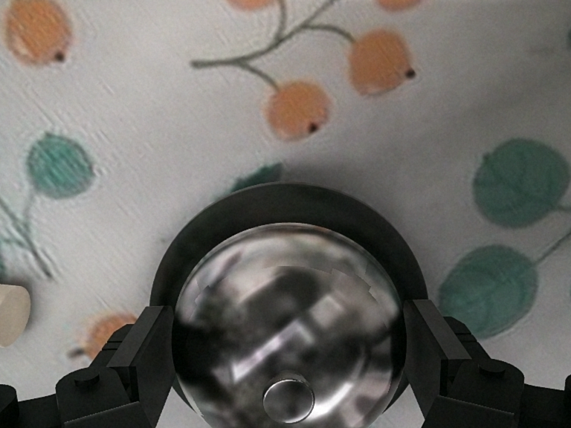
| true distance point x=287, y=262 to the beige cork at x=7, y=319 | 10.1 centimetres. |
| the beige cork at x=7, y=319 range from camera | 16.9 centimetres. |
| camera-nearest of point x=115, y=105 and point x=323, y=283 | Point x=323, y=283. |
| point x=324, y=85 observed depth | 16.8 centimetres. |
